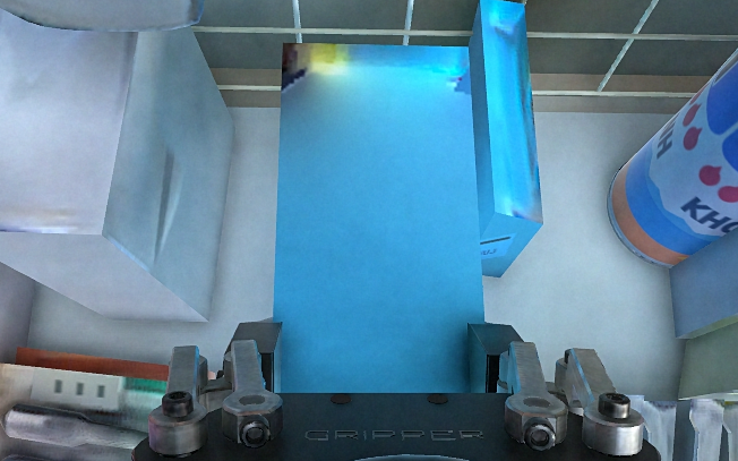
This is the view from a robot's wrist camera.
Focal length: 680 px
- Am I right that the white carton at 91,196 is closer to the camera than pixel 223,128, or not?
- yes
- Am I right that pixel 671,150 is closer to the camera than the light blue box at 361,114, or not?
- no
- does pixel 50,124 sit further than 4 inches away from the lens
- yes
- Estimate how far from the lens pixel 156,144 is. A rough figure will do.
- 0.26 meters
